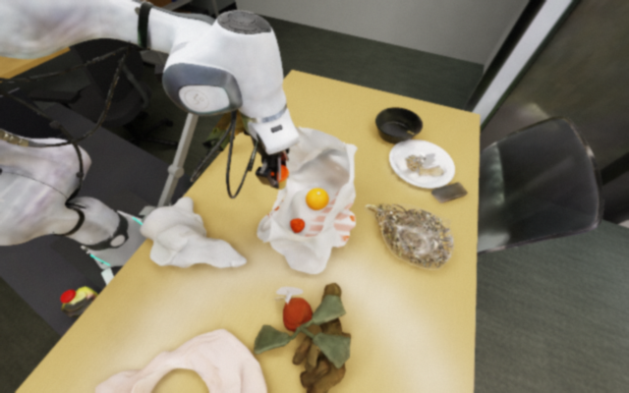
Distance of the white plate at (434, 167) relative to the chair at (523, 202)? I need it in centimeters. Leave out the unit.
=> 29.5
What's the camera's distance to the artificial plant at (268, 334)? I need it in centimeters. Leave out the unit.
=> 56.3
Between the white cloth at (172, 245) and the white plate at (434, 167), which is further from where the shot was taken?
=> white plate
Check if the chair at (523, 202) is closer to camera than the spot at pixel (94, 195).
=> Yes
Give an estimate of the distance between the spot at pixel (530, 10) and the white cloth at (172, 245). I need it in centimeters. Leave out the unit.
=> 178.3
